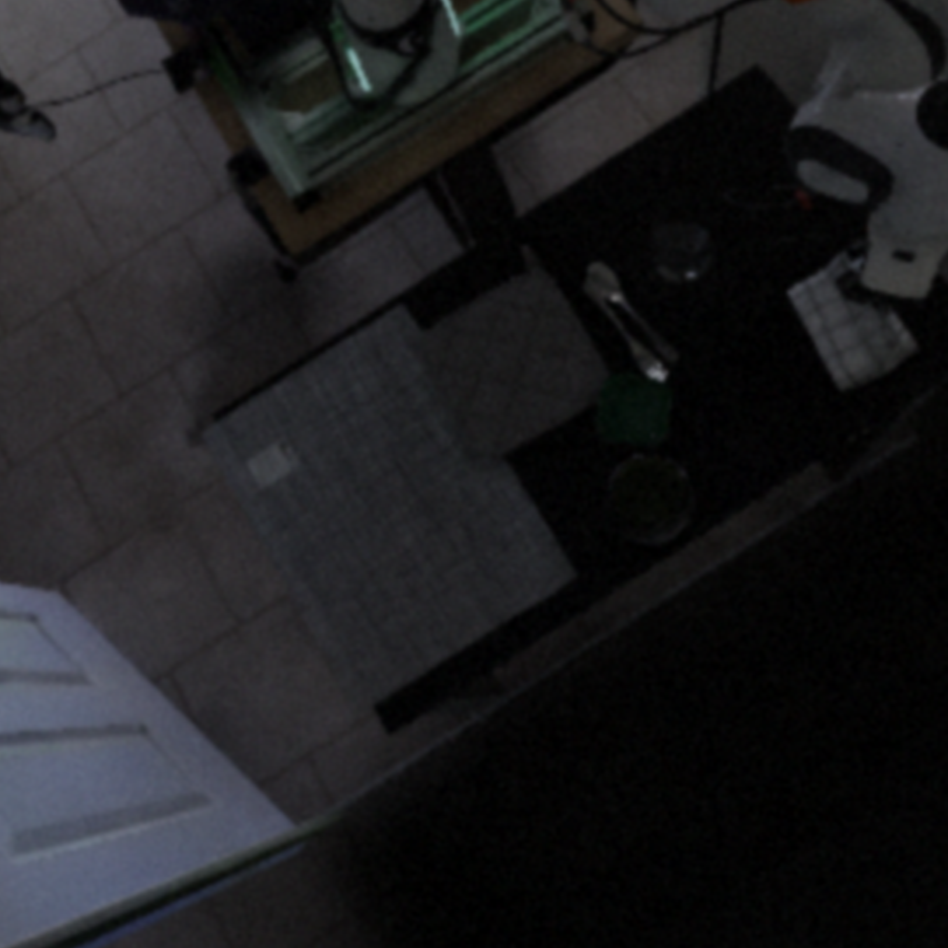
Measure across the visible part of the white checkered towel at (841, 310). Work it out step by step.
Real span ≈ 15.0 cm
Edge pixels: (817, 272), (882, 373)
Span in the image = √((882 − 817)² + (373 − 272)²) = 120 px
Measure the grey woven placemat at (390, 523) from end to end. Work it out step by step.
Real span ≈ 44.6 cm
Edge pixels: (294, 370), (467, 646)
Span in the image = √((467 − 294)² + (646 − 370)²) = 326 px
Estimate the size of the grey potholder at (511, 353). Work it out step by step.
Real span ≈ 20.9 cm
Edge pixels: (440, 397), (574, 315)
Span in the image = √((574 − 440)² + (397 − 315)²) = 157 px
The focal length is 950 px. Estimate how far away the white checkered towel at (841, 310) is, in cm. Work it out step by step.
Depth = focal length × real span / span in the image = 950 × 15.0 / 120 = 118.8 cm
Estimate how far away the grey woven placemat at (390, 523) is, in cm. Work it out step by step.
Depth = focal length × real span / span in the image = 950 × 44.6 / 326 = 130.0 cm
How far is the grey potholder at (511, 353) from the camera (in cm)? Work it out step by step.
Depth = focal length × real span / span in the image = 950 × 20.9 / 157 = 126.5 cm
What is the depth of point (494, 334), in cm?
127.0
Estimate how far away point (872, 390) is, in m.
1.182
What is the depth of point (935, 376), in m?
1.174
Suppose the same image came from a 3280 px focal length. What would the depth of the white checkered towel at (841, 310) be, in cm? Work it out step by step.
Depth = focal length × real span / span in the image = 3280 × 15.0 / 120 = 410.0 cm
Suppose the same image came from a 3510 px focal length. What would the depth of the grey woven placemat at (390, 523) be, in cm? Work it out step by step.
Depth = focal length × real span / span in the image = 3510 × 44.6 / 326 = 480.2 cm
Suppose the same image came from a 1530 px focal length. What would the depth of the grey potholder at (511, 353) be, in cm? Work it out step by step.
Depth = focal length × real span / span in the image = 1530 × 20.9 / 157 = 203.7 cm
